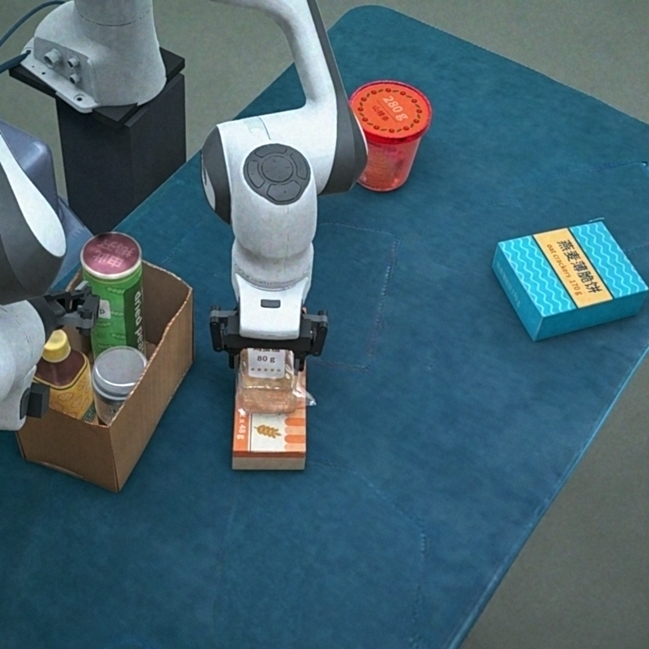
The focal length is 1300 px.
Operator: Which object has the greater depth, the spot at (452, 190) or the spot at (29, 253)? Tell me briefly.
Robot: The spot at (452, 190), by depth.
Operator: If I'm looking through this camera, how far away is the blue cracker box located at (549, 300)? Tell me briefly.
Robot: It's 169cm away.
Operator: the depth at the spot at (575, 327)? Tell me briefly.
Robot: It's roughly 172cm from the lens.
Operator: Say the depth of the spot at (561, 173). Tell me briefly.
Robot: 191cm from the camera.
